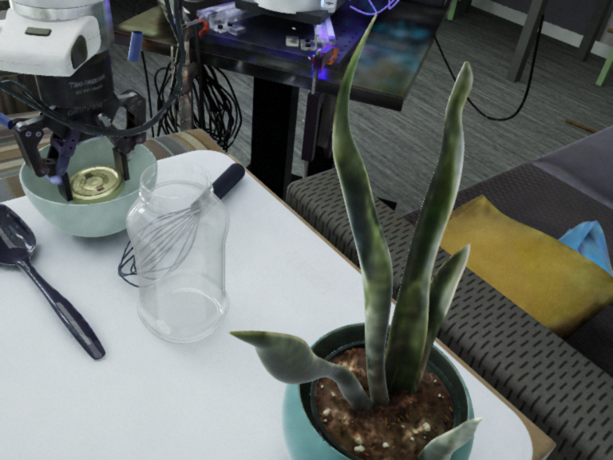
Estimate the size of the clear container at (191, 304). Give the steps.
Physical span ≈ 17.5 cm
Edge pixels: (177, 159), (177, 344)
Span in pixels = 344 - 159 = 185 px
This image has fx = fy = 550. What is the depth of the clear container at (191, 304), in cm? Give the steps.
Distance from the camera = focal length · physical span / span in pixels = 550 · 17.5 / 185 = 52.0 cm
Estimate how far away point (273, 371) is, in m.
0.271
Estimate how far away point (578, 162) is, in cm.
138.8
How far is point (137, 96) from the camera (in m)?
0.621
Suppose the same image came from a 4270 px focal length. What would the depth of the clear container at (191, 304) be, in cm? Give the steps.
Distance from the camera = focal length · physical span / span in pixels = 4270 · 17.5 / 185 = 403.9 cm
